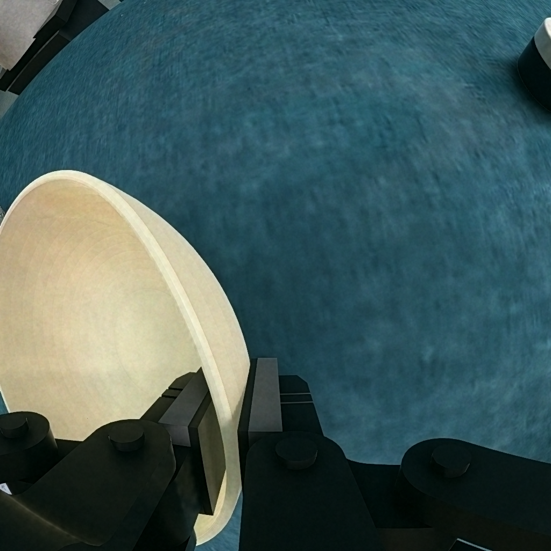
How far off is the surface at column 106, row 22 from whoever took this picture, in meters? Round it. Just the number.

0.13

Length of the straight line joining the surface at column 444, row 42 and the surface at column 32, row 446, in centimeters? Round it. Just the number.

19

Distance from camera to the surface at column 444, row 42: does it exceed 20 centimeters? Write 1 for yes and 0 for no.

0

